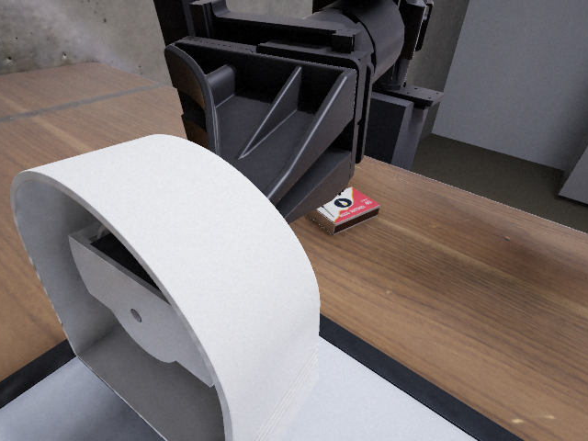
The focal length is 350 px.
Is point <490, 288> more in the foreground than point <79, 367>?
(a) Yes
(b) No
b
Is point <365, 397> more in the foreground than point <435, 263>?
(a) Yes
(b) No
a
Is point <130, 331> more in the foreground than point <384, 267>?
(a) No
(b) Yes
b
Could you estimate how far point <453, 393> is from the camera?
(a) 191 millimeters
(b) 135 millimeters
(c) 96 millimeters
a
